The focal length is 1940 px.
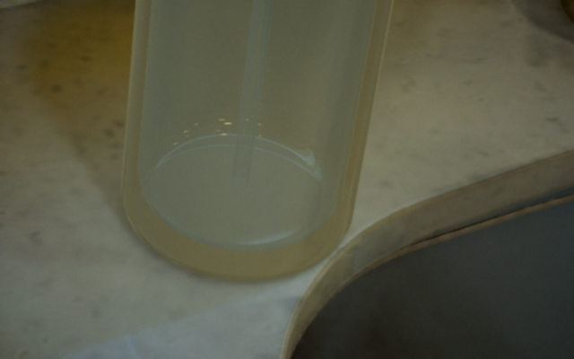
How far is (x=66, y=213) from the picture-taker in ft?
1.750

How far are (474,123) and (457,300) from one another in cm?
6.5

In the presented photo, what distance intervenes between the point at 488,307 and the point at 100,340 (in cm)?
17.2

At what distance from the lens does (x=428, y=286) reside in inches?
23.87

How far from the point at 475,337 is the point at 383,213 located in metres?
0.102

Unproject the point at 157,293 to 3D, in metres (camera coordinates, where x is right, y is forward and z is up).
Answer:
(-0.034, 0.514, -0.030)

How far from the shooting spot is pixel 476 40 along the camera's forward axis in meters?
0.614

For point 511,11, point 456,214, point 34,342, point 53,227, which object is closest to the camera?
point 34,342

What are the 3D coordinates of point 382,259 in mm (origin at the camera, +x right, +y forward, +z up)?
(28, 565, -23)

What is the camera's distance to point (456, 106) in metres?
0.588

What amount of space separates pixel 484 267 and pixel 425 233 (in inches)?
2.24

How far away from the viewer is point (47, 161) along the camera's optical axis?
549 millimetres

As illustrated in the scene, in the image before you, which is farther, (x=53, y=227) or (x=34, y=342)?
(x=53, y=227)

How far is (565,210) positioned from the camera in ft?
2.027

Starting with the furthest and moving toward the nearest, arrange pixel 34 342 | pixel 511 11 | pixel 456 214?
pixel 511 11
pixel 456 214
pixel 34 342

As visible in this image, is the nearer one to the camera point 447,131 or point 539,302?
point 447,131

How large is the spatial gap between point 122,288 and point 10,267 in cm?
3.0

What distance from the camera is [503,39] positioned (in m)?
0.616

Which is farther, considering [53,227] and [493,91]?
[493,91]

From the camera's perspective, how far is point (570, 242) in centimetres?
63.0

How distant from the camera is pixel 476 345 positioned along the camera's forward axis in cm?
63.7

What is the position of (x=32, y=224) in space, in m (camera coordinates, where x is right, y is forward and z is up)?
(-0.069, 0.528, -0.012)

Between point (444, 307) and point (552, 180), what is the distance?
0.060 m
